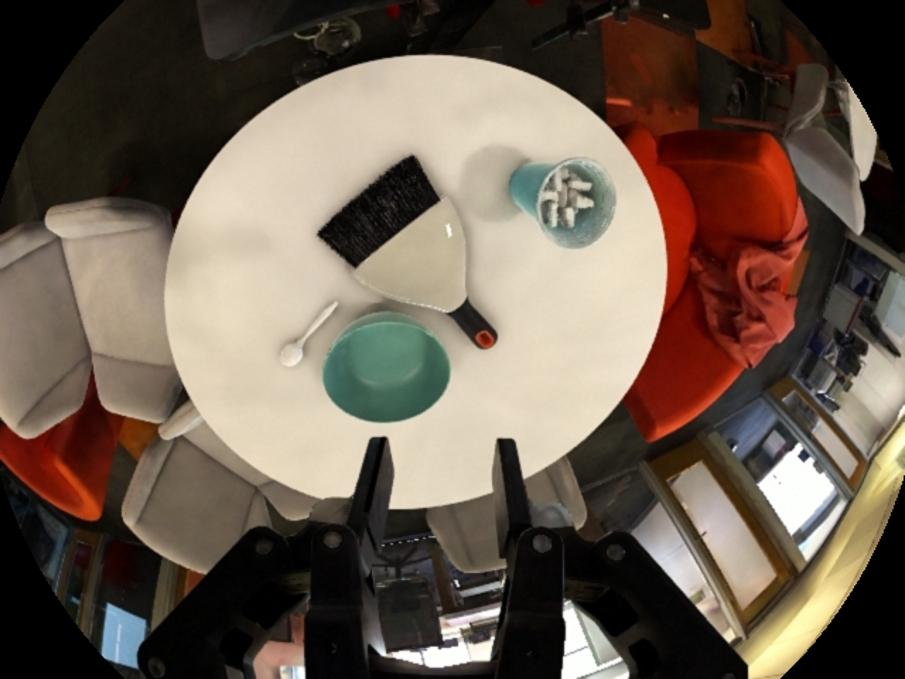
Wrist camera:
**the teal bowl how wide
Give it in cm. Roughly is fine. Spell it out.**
seventeen centimetres

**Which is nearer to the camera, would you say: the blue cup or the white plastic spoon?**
the blue cup

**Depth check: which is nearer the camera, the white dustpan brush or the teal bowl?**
the white dustpan brush

